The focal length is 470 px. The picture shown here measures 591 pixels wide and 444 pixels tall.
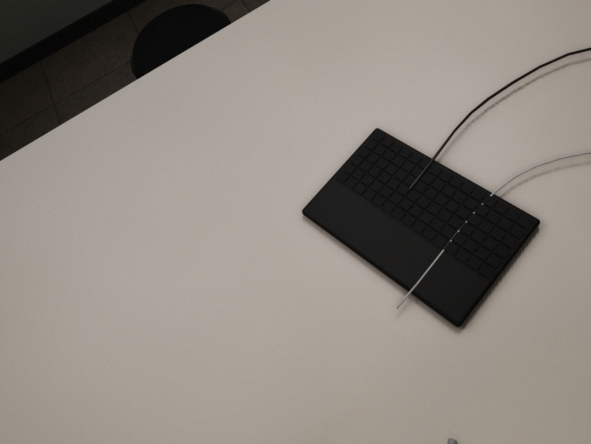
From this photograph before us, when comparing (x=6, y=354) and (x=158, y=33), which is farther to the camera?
(x=158, y=33)

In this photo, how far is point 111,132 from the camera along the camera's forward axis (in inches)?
38.03

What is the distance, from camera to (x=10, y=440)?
734 mm

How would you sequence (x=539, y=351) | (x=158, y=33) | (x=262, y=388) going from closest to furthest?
(x=539, y=351) < (x=262, y=388) < (x=158, y=33)

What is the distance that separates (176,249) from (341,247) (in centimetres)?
28.8

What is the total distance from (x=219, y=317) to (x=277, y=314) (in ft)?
0.314

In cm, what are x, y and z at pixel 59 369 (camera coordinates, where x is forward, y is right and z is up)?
(76.6, -38.4, -24.0)

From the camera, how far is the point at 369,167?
77.5 centimetres

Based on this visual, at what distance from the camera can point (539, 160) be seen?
73.3cm

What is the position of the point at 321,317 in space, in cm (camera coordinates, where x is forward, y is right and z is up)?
(70.6, 3.9, -14.2)

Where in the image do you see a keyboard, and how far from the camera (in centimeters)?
(427,222), 71.2 centimeters

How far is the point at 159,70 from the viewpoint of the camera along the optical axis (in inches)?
39.83

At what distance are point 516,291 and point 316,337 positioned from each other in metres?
0.290

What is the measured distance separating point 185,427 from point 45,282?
0.382 metres

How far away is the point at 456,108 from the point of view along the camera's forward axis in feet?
2.643

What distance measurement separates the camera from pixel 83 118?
39.45 inches

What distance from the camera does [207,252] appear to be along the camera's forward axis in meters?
0.796

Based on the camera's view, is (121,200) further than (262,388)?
Yes
